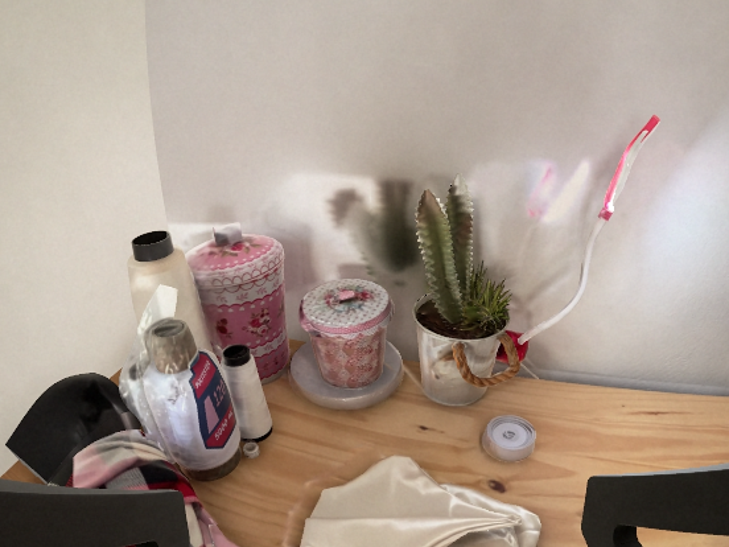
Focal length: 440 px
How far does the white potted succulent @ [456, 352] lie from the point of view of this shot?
17.9 in
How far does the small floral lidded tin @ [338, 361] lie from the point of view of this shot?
20.3 in
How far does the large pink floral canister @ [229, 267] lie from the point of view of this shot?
20.0 in
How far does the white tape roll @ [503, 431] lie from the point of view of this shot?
18.1 in
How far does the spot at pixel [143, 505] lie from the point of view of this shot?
2.6 in
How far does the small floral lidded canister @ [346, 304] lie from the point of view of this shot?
20.5 in
